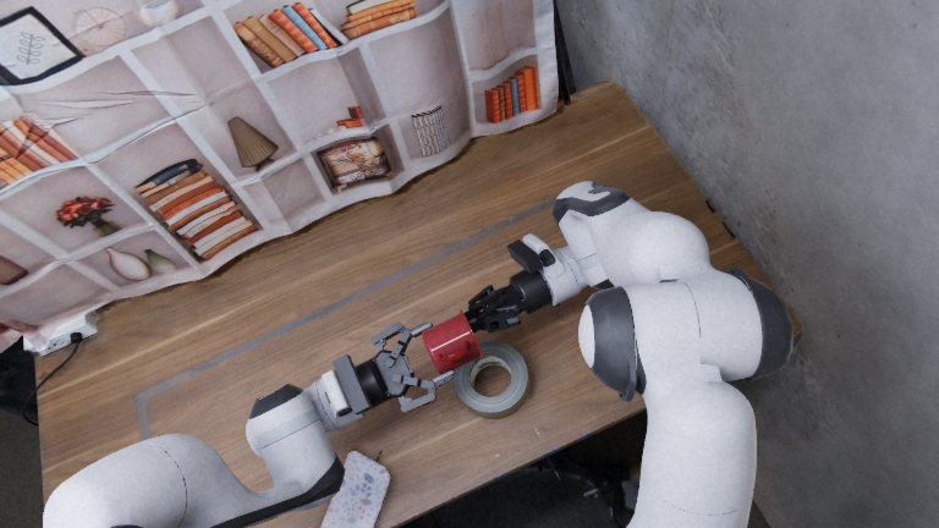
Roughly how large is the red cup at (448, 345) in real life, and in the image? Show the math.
Real size ≈ 7.9 cm
Edge pixels: (429, 355), (473, 333)
Size in the image = √((473 - 429)² + (355 - 333)²) = 49 px
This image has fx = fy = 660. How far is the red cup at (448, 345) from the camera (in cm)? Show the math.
Depth = focal length · real size / size in the image = 660 · 7.9 / 49 = 106.4 cm
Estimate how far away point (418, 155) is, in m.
1.445
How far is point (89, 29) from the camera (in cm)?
95.2
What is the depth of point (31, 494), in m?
2.242
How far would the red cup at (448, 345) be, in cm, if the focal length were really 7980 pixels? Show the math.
Depth = focal length · real size / size in the image = 7980 · 7.9 / 49 = 1286.6 cm
